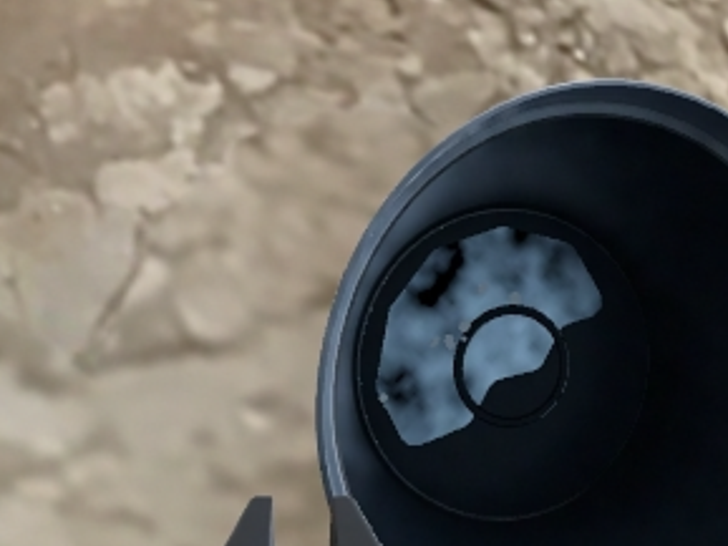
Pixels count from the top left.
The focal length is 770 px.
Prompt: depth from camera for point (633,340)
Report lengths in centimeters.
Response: about 26.1 cm

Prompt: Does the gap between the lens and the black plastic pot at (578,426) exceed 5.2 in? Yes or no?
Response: yes

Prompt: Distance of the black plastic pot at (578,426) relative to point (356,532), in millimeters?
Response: about 176 mm

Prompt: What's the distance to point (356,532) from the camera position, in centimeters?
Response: about 10.0 cm

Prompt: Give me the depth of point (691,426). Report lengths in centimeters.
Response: about 23.7 cm

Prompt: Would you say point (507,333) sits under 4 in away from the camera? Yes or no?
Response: no

